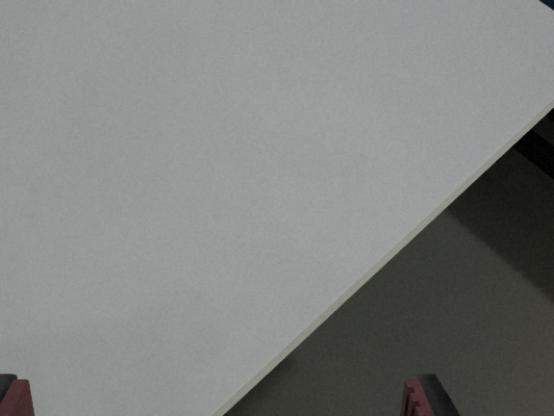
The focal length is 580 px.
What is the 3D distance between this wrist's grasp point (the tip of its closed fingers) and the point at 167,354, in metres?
0.06

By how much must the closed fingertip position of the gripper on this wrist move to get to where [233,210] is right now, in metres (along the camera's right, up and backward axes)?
(-0.003, 0.039, -0.083)

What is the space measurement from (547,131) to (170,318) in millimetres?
1128

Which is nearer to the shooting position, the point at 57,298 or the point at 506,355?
the point at 57,298

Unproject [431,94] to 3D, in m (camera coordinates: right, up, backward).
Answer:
(0.066, 0.048, -0.255)

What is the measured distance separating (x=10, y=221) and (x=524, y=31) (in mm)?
237

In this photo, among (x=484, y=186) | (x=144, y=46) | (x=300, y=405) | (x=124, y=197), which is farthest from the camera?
(x=484, y=186)

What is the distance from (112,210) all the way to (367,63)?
0.13 meters

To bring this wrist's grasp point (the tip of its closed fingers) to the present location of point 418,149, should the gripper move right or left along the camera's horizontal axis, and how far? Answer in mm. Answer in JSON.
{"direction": "right", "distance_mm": 72}

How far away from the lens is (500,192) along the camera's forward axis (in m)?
1.10

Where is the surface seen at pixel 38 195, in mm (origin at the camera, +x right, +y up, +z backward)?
(-93, 5, -223)

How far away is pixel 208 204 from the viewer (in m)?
0.23

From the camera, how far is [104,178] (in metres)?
0.23

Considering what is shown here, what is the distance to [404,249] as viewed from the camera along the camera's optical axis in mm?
1039

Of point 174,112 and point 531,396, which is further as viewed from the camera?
point 531,396

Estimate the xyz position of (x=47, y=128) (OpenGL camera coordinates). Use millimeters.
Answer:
(-95, 33, -236)

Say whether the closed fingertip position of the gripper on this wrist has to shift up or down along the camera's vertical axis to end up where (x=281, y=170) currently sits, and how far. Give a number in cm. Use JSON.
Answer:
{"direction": "up", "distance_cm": 5.5}

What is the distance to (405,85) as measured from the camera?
10.09 inches

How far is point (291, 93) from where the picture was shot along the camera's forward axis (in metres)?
0.25

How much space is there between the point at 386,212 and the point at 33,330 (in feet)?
0.45

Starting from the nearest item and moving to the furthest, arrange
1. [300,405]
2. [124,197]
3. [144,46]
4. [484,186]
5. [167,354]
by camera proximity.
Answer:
1. [167,354]
2. [124,197]
3. [144,46]
4. [300,405]
5. [484,186]

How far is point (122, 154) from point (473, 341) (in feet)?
2.85

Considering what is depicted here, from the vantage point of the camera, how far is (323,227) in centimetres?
22.5

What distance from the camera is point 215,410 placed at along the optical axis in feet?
0.64

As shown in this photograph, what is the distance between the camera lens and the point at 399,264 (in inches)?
40.41

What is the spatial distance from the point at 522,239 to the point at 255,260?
954mm
